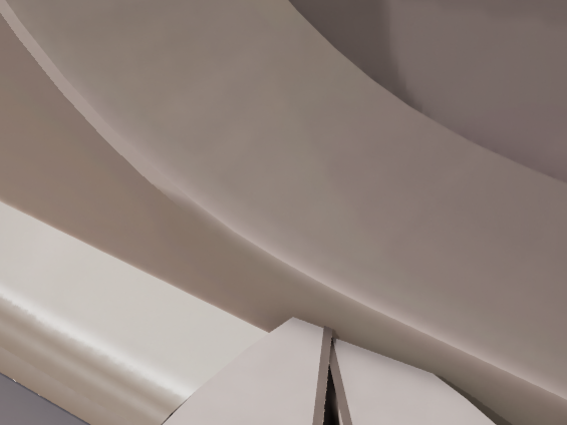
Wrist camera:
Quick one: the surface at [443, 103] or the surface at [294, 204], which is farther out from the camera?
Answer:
The farther one is the surface at [443, 103].
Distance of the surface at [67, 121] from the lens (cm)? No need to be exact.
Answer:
9 centimetres from the camera.
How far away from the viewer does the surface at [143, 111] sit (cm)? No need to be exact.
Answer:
The camera is 9 centimetres from the surface at [143, 111].
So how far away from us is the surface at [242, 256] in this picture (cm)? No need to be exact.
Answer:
I'd say 9 centimetres.
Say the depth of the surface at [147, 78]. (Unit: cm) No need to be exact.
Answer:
Roughly 9 centimetres.
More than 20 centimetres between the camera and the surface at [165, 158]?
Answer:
Nope
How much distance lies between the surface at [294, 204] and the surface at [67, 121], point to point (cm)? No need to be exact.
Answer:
Somewhere around 2 centimetres.
